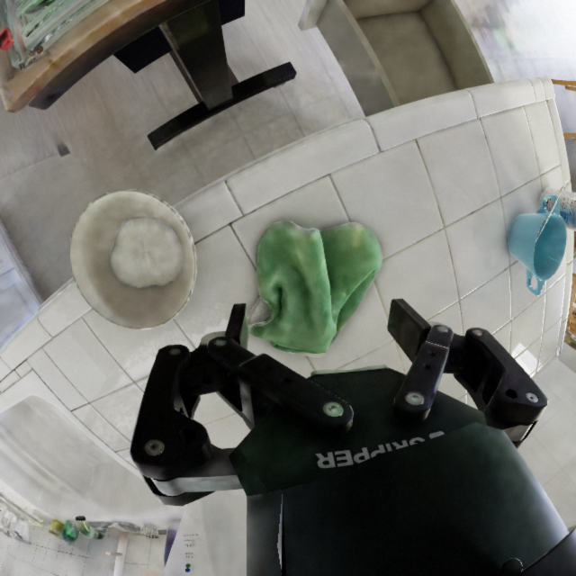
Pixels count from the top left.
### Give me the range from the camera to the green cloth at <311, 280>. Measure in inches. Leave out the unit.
10.5

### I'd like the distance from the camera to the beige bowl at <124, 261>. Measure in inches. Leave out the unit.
10.0

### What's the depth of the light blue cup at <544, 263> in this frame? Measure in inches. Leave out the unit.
11.8

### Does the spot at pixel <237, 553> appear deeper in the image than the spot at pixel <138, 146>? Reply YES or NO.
NO.

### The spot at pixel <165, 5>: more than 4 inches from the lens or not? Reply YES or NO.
YES.

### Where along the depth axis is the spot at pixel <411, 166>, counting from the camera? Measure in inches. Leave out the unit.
10.7

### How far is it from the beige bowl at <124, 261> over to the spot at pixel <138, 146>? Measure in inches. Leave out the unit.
40.5

